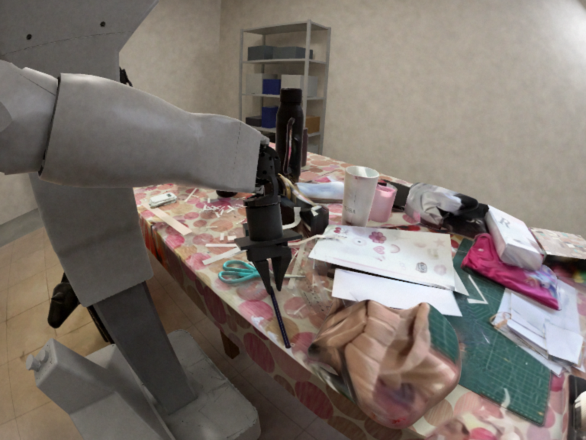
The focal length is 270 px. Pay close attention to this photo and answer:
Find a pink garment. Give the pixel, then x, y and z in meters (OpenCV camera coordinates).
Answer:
(536, 287), at (0.571, 0.159, 0.447)

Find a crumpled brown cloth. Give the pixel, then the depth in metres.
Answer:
[414,371], 0.288 metres

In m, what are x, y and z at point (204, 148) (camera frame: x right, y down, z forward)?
(-0.096, -0.078, 0.281)

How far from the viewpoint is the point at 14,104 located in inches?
4.00

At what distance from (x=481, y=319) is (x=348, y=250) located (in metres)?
0.31

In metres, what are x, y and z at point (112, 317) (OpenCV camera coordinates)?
(-0.356, 0.192, 0.433)

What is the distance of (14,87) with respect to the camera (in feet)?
0.33

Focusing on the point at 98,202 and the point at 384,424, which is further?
the point at 98,202

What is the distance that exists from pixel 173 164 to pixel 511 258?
0.73 meters

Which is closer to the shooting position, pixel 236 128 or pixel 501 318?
pixel 236 128

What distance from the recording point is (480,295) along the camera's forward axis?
18.38 inches

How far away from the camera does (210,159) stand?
0.29m

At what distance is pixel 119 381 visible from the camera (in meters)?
0.56

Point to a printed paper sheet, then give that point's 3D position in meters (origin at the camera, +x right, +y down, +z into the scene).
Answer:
(429, 257), at (0.301, 0.083, 0.544)

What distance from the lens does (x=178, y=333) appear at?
956 millimetres

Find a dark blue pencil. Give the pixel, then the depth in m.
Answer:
(285, 338), 0.383 m

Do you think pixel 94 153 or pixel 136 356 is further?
pixel 136 356

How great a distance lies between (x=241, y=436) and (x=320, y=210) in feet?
2.38

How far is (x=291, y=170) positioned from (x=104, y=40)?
70.8 centimetres

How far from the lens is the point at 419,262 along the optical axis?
538mm

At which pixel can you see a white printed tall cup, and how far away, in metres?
[360,185], 0.615 metres

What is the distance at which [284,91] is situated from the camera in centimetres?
78.8
